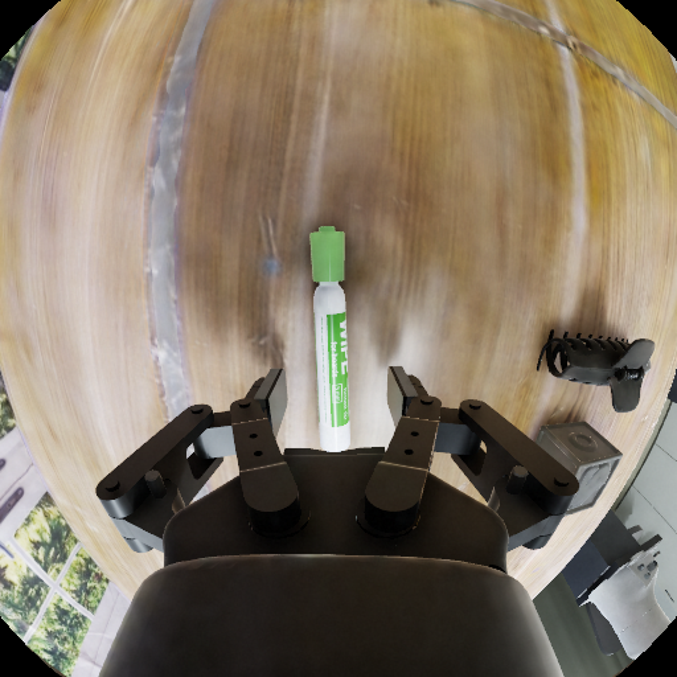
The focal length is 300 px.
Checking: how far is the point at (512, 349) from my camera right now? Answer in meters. 0.169m
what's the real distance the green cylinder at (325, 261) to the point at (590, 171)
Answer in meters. 0.195m
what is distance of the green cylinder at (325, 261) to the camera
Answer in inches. 5.4in
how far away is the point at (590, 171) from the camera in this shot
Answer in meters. 0.133m
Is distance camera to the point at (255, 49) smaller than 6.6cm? No
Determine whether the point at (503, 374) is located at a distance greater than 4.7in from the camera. Yes
